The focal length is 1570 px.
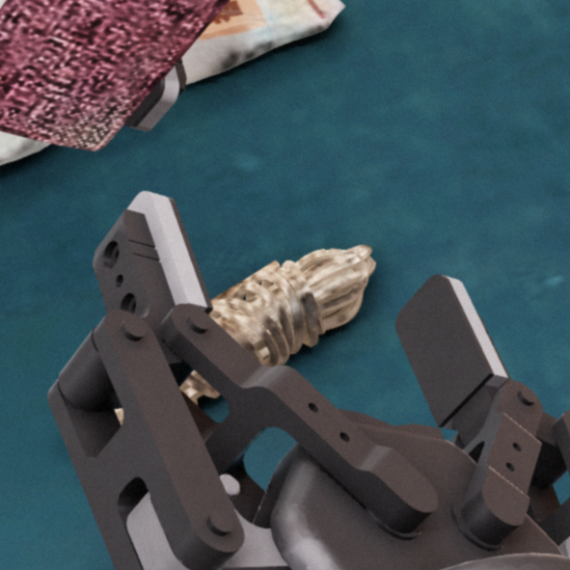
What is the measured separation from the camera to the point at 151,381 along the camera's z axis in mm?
311

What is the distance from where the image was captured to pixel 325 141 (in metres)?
0.865

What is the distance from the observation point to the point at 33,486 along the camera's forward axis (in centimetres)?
74.9

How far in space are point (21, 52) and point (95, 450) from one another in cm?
16.8

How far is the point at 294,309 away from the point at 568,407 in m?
0.143

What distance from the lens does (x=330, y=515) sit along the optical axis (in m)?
0.316

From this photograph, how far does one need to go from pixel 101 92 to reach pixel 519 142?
43.0 cm

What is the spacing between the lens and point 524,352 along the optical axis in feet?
2.567

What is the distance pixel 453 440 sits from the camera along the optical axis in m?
0.400

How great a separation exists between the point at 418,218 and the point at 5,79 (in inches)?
15.91

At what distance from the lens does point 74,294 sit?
812 mm

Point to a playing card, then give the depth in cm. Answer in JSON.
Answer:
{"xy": [60, 57], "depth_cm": 45.5}

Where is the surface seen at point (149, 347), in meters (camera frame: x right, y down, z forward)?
(-0.027, 0.013, 0.318)

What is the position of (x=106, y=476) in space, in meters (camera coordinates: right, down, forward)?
(-0.035, 0.038, 0.310)

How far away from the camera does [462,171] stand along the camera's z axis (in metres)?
0.850
